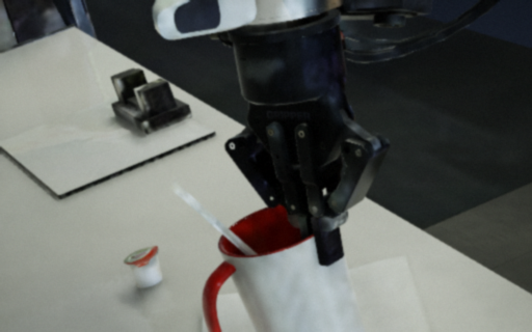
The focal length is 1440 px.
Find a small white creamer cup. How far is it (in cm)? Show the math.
Pixel: (145, 271)
Opposite edges: (131, 271), (159, 264)
Apparent span = √((159 − 131)² + (271 − 264)²) = 29 px
Physical span ≈ 2.7 cm
Depth = focal length × physical span / apparent span = 1440 × 2.7 / 29 = 134.1 cm
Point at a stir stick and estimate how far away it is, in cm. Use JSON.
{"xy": [246, 252], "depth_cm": 107.3}
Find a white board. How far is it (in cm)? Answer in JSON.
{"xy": [102, 151], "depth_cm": 172.5}
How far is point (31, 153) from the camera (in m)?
1.799
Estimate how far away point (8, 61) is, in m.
2.317
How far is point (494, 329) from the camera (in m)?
1.082
